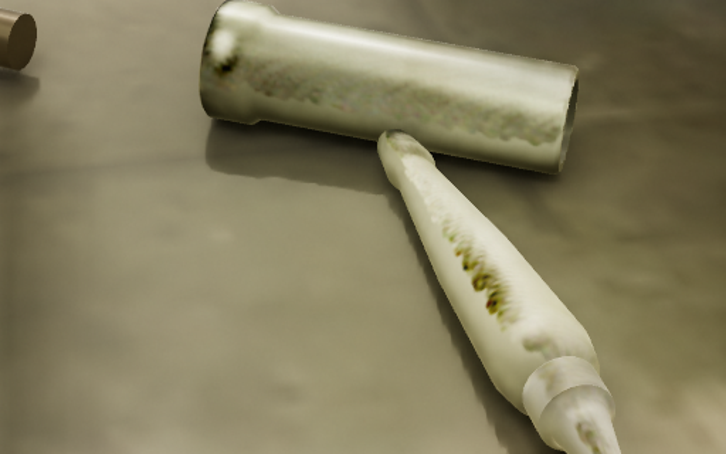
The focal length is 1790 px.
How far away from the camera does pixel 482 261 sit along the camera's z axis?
1.036 ft

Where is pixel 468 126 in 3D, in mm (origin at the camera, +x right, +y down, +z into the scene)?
(22, -20, 366)

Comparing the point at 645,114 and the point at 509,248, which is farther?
the point at 645,114

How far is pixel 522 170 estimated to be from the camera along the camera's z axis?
0.38 m

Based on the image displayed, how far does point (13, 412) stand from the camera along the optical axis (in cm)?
29.9

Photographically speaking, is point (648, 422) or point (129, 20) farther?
point (129, 20)

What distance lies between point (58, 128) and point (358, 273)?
8.4cm

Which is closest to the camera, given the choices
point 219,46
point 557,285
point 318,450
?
point 318,450

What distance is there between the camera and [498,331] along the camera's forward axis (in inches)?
11.75

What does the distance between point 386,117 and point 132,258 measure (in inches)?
2.50

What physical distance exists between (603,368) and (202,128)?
114 millimetres

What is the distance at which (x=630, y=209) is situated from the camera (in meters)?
0.37

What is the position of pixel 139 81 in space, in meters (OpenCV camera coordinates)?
(-0.051, -0.033, 0.405)

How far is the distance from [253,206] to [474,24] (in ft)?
0.34

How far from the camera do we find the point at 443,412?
30.4cm

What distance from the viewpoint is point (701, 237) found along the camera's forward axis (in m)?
0.36

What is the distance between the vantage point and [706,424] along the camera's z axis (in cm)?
30.4

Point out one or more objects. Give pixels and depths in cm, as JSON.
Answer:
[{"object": "white tube", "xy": [548, 346], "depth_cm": 29.2}, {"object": "silver socket", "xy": [409, 75], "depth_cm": 36.7}]
